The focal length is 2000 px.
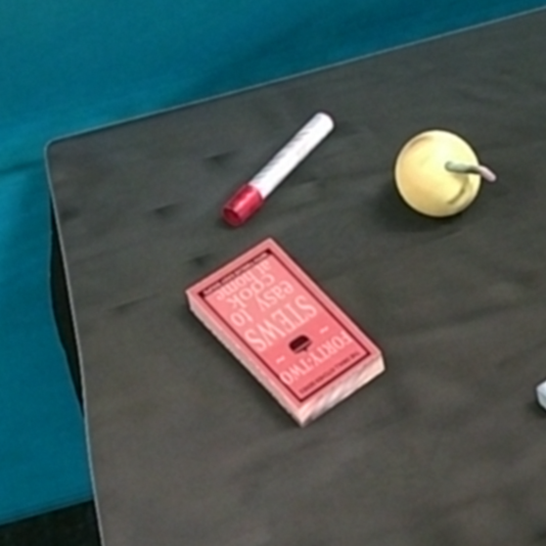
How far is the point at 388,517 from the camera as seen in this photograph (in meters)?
1.360

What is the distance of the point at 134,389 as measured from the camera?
1498mm

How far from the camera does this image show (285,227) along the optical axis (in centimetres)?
160.3

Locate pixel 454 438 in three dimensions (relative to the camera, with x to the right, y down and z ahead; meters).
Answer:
(0.126, 0.116, 1.402)

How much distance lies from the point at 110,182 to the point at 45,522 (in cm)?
61.6

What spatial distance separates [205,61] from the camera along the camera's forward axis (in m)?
1.740

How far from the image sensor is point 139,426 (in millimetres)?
1469

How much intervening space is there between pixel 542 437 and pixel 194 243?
14.22 inches

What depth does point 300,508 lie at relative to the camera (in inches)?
54.36

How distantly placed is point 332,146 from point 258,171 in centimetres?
6.5

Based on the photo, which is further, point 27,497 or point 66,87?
point 27,497

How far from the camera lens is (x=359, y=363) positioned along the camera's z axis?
144.9 cm

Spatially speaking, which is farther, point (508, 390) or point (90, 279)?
point (90, 279)

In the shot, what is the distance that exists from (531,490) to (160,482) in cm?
26.3

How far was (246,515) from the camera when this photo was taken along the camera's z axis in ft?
4.545

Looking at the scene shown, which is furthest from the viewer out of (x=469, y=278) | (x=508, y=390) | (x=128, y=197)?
(x=128, y=197)

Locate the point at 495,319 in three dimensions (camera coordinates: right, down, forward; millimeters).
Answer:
(164, 34, 1481)
